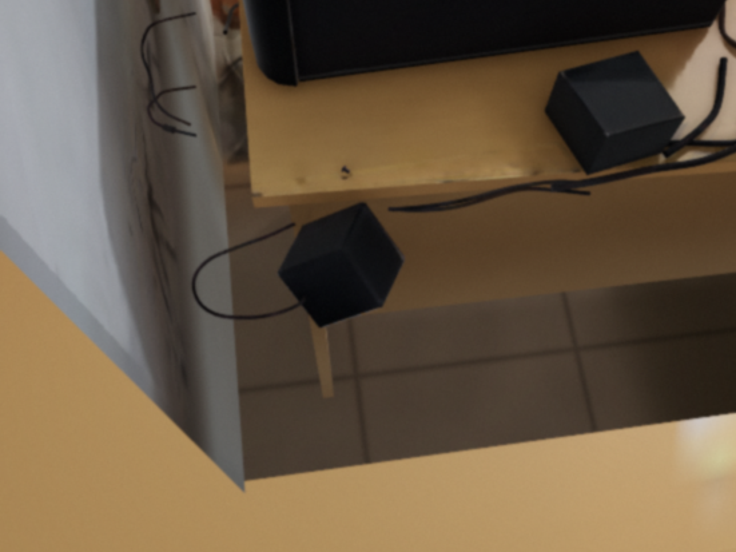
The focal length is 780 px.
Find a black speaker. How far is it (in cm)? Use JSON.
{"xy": [349, 250], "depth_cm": 60.0}
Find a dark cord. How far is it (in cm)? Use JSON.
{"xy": [168, 127], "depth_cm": 66.4}
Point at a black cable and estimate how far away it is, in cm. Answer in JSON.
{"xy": [700, 127], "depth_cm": 66.8}
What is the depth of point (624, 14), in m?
0.677
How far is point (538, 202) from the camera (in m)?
0.793
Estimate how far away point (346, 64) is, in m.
0.658
